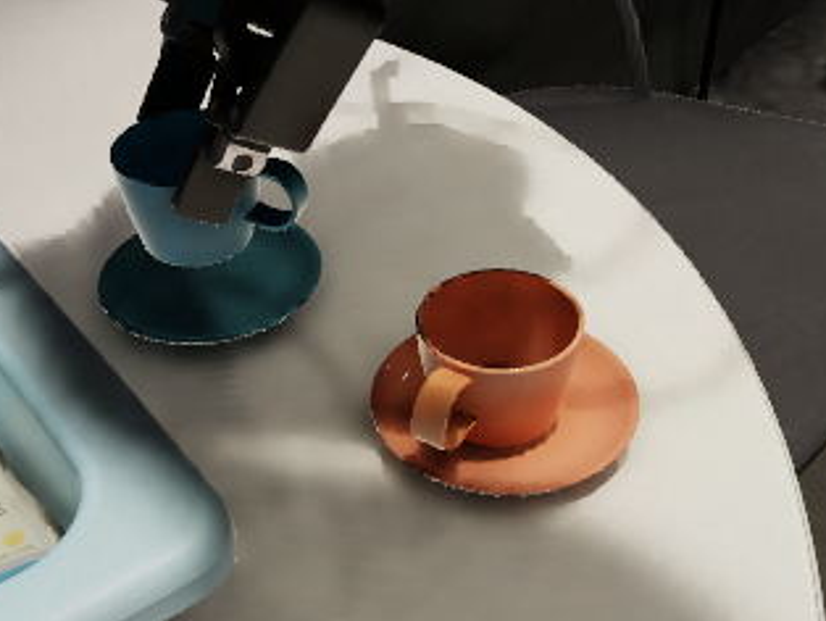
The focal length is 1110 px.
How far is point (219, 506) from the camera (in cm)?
26.2
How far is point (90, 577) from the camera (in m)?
0.246
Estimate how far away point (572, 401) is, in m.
0.412
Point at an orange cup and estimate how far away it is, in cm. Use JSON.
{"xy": [498, 388], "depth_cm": 37.0}
